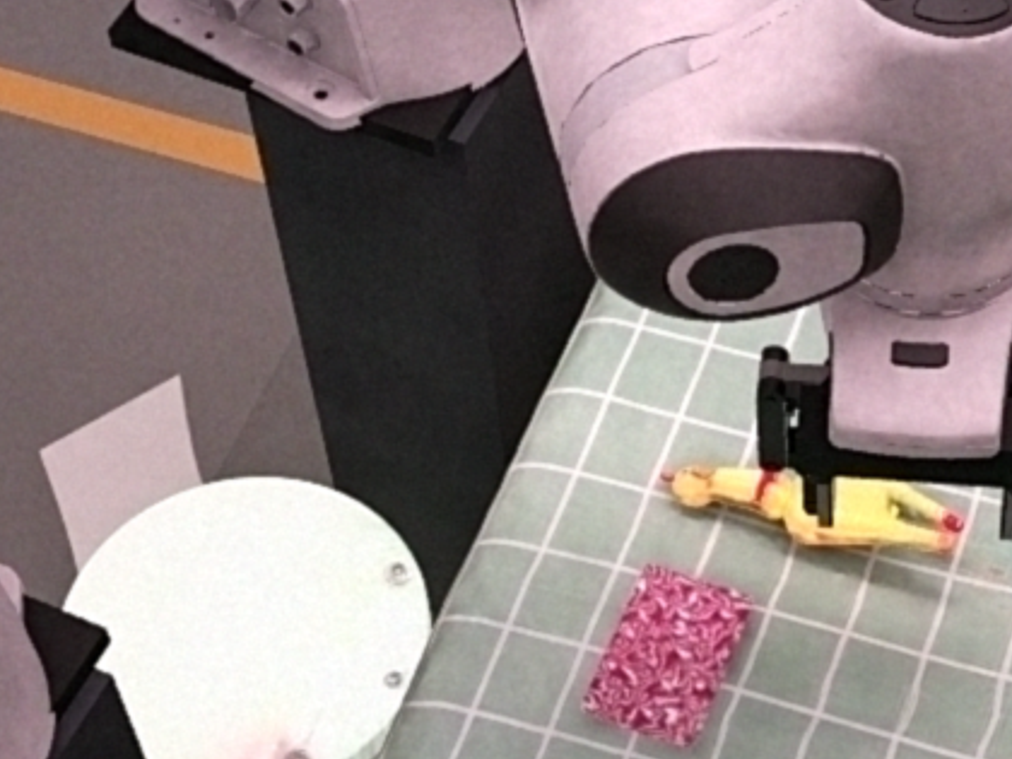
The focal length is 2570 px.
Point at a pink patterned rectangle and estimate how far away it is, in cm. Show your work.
Pixel: (639, 675)
Opposite edges: (613, 631), (722, 675)
Size in pixels = sqrt((722 - 613)**2 + (675 - 631)**2) = 118 px
Real size ~ 5.6 cm
Depth = focal length * real size / size in pixels = 2570 * 5.6 / 118 = 122.0 cm
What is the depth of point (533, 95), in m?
1.464
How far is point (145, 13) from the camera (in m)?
1.424
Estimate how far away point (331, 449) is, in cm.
172.3
